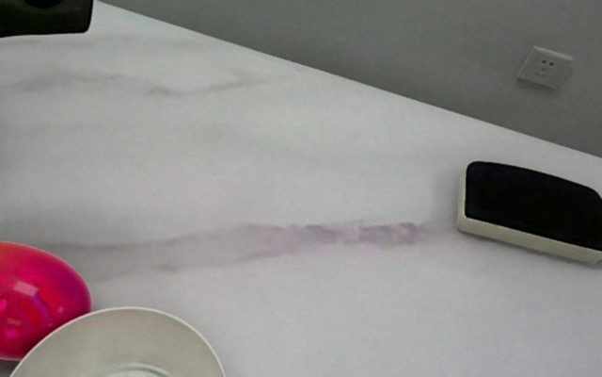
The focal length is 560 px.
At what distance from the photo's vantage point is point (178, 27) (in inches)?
21.81

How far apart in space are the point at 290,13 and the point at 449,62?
389 millimetres

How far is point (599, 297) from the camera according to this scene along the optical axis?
0.421 m

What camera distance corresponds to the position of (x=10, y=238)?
387 mm

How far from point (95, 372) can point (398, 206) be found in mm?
249

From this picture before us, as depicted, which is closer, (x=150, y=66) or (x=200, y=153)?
(x=200, y=153)

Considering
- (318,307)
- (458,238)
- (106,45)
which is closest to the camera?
(318,307)

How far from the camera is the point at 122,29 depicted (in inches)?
21.30

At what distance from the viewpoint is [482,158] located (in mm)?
496

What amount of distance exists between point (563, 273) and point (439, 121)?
6.76 inches

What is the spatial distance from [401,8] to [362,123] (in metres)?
0.825

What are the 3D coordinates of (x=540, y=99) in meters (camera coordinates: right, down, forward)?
(0.559, -0.208, 1.314)

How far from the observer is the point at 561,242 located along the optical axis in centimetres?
42.3

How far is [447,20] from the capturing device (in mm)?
1229

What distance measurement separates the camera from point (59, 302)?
1.023 feet

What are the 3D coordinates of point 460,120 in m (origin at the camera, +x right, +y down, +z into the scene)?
(0.149, -0.064, 0.524)

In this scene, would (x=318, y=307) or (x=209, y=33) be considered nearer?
(x=318, y=307)

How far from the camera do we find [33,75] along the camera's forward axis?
487 millimetres

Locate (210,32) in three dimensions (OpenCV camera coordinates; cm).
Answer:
(-23.0, -39.5, 142.7)

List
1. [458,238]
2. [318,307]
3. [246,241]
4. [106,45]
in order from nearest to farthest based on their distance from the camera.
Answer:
[318,307] < [246,241] < [458,238] < [106,45]

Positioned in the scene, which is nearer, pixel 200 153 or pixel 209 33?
pixel 200 153

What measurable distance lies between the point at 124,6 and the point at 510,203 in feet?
4.159

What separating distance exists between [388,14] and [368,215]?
3.034ft
